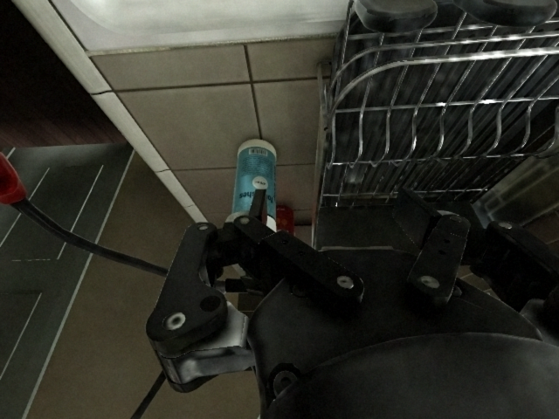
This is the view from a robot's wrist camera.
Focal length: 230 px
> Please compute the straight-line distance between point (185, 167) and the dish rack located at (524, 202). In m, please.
Approx. 0.543 m
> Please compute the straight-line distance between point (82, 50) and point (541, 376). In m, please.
Approx. 0.387 m
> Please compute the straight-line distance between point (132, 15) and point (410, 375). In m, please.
Approx. 0.336 m
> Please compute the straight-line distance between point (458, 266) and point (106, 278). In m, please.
Approx. 1.402 m
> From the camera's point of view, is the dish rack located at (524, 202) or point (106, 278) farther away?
Point (106, 278)
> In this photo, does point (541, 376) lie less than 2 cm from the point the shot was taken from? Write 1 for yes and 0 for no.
0
